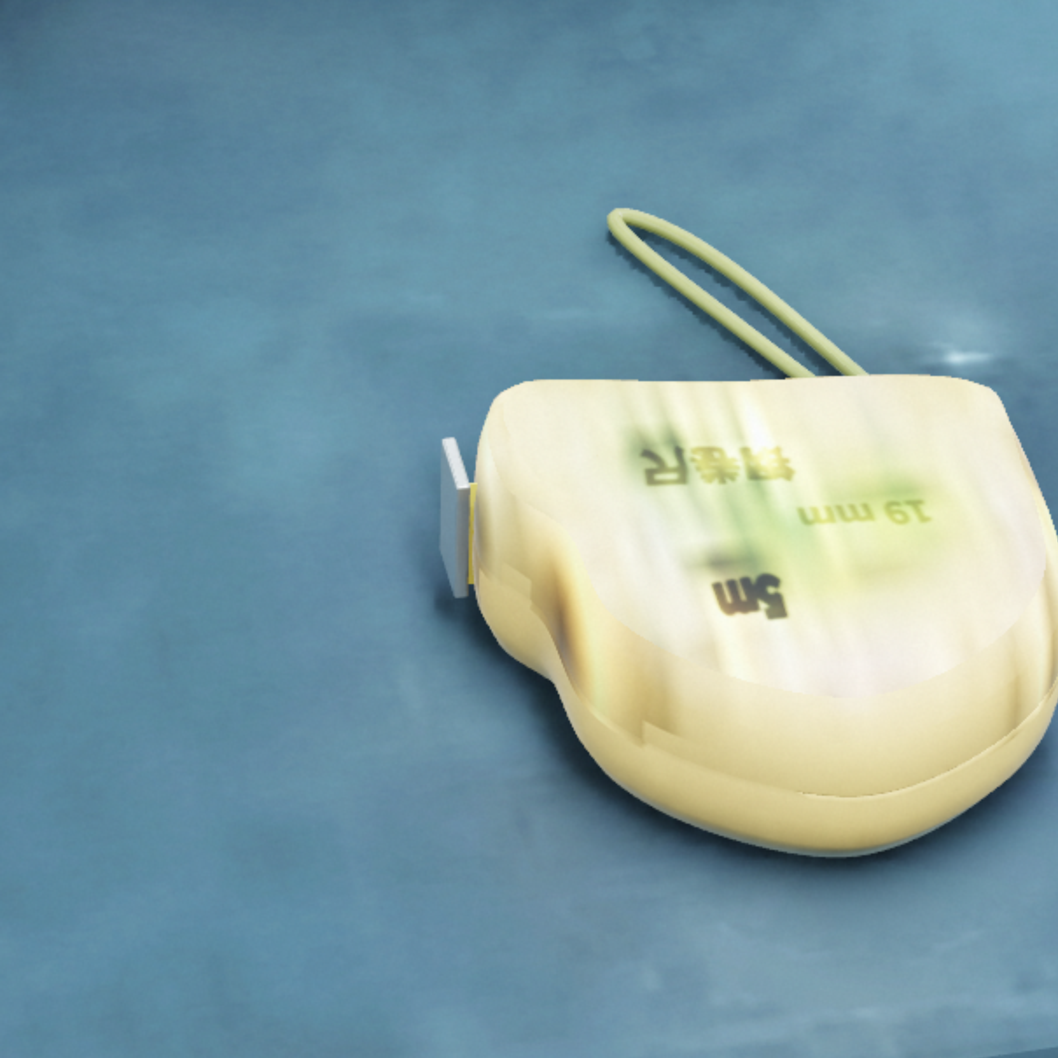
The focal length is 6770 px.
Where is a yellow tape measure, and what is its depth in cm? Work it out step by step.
Location: (740, 563)
Endpoints: (484, 423), (1051, 716)
Size in the image = √((1051 − 484)² + (716 − 423)²) = 638 px
Real size ≈ 8.8 cm
Depth = focal length × real size / size in the image = 6770 × 8.8 / 638 = 93.4 cm
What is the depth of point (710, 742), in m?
0.889
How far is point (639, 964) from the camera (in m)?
0.888
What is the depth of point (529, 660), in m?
0.926
